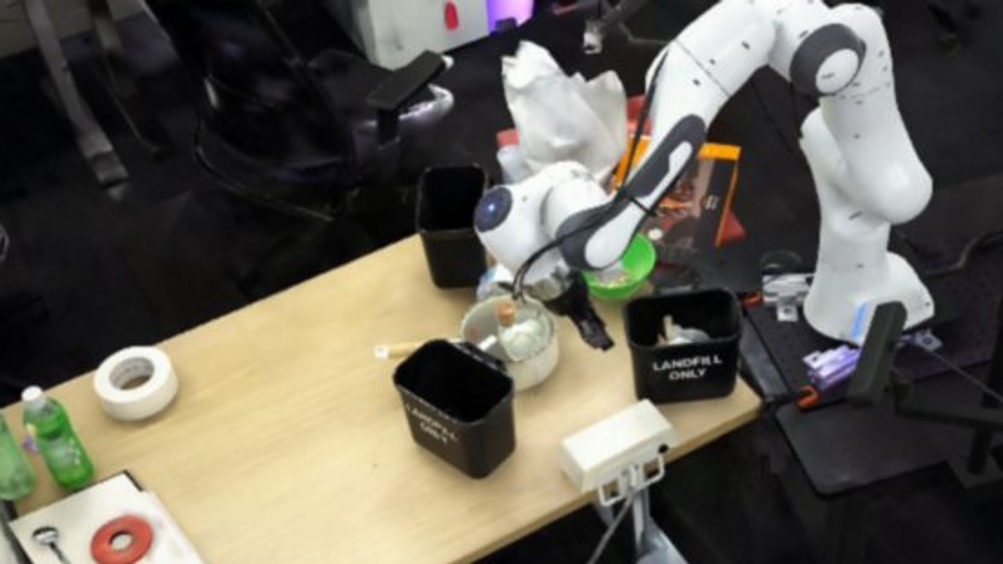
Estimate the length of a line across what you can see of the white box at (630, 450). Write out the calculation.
Actual span ≈ 18.8 cm
Edge pixels: (571, 480), (674, 428)
Span in pixels = √((674 − 571)² + (480 − 428)²) = 115 px
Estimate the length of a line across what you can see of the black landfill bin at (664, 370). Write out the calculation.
Actual span ≈ 19.6 cm
Edge pixels: (678, 286), (693, 402)
Span in pixels = √((693 − 678)² + (402 − 286)²) = 117 px
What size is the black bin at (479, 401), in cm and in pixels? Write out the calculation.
Actual span ≈ 23.1 cm
Edge pixels: (410, 353), (511, 454)
Span in pixels = √((511 − 410)² + (454 − 353)²) = 143 px
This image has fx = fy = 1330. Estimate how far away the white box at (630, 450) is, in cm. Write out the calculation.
Distance from the camera = focal length × actual span ÷ span in pixels = 1330 × 18.8 ÷ 115 = 217.4 cm
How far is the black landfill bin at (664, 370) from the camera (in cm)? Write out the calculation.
Distance from the camera = focal length × actual span ÷ span in pixels = 1330 × 19.6 ÷ 117 = 222.8 cm
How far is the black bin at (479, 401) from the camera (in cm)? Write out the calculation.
Distance from the camera = focal length × actual span ÷ span in pixels = 1330 × 23.1 ÷ 143 = 214.8 cm
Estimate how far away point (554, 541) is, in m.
2.982
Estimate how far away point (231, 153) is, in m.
3.361
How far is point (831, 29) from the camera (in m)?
1.773
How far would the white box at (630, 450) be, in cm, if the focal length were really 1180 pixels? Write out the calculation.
Distance from the camera = focal length × actual span ÷ span in pixels = 1180 × 18.8 ÷ 115 = 192.9 cm
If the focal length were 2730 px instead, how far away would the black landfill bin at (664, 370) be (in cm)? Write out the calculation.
Distance from the camera = focal length × actual span ÷ span in pixels = 2730 × 19.6 ÷ 117 = 457.3 cm
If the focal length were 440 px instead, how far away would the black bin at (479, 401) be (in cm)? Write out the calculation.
Distance from the camera = focal length × actual span ÷ span in pixels = 440 × 23.1 ÷ 143 = 71.1 cm
